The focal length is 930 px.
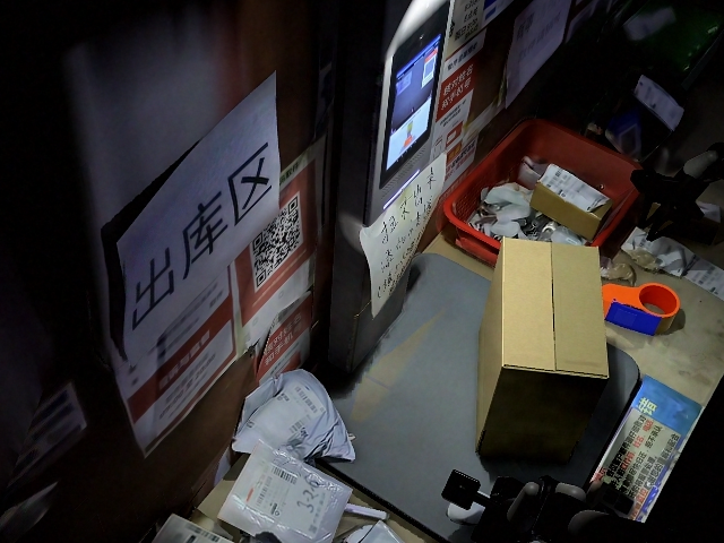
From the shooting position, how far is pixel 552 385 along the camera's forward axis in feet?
4.476

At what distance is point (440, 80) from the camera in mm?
1305

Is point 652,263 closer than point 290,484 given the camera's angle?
No

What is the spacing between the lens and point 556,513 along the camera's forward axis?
3.744 feet

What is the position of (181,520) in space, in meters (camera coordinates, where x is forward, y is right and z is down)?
(1.359, -0.263, 0.364)

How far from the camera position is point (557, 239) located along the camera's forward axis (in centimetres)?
180.9

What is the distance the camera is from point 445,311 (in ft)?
5.664

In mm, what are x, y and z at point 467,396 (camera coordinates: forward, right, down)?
(1607, 183, 216)

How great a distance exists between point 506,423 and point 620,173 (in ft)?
2.390

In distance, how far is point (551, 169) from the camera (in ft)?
5.997

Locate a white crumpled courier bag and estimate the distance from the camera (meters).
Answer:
[300,415], 1.497 meters

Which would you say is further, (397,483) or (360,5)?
(397,483)

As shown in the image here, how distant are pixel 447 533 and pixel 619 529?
427mm

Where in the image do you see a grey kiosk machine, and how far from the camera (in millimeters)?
(391, 194), 1350 millimeters

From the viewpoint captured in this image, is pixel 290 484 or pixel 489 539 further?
pixel 290 484

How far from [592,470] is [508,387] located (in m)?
0.271

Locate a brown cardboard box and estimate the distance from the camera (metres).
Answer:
(518, 420), 1.443 metres

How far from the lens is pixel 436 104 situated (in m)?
1.334

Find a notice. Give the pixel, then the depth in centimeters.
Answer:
[627, 470], 156.3 centimeters

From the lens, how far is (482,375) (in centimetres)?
156.4

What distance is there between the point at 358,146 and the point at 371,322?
427 mm
